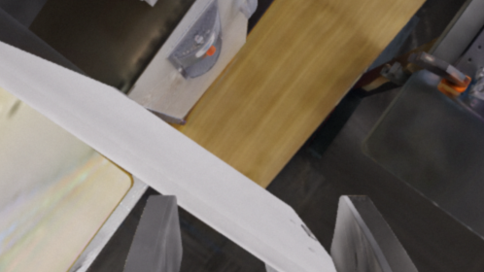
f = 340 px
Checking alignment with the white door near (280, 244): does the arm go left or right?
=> right
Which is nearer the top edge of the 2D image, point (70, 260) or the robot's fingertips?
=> the robot's fingertips
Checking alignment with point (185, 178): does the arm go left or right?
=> left
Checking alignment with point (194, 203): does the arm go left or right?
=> left
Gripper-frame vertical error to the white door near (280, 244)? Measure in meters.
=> 0.072 m down
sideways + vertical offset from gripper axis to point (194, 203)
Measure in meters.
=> 0.025 m left / 0.041 m down
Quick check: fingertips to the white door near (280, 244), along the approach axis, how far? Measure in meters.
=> 0.066 m
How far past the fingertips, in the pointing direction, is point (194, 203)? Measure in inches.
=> 2.5 in
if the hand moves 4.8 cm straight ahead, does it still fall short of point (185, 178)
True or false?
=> true
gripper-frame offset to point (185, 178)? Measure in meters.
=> 0.033 m left / 0.042 m down / 0.088 m forward
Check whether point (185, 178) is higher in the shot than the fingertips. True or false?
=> true
